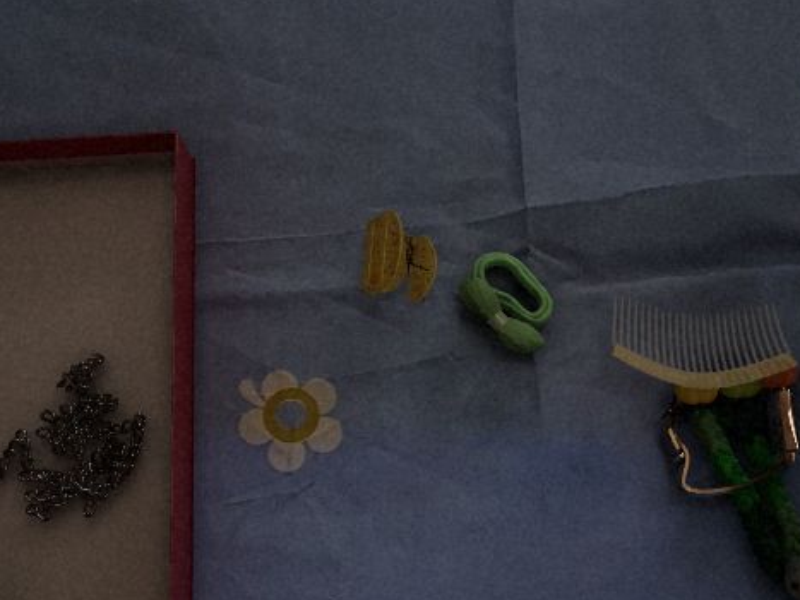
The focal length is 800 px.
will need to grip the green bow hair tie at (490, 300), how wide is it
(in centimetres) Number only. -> 4.3
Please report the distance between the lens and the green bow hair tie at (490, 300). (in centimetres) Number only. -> 36.7
